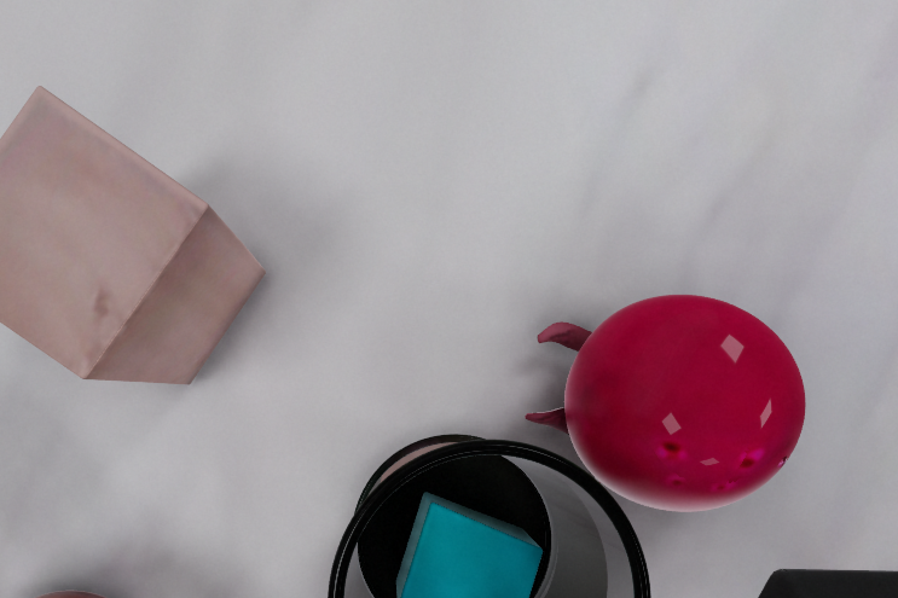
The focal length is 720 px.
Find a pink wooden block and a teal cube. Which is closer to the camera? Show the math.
Pink wooden block: pixel (123, 280), depth ≈ 19.9 cm
Teal cube: pixel (473, 586), depth ≈ 25.5 cm
Compare the depths: 19.9 < 25.5
Closer to the camera: pink wooden block
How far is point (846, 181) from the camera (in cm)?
31.1
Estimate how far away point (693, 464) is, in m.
0.232
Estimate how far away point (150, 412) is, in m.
0.299
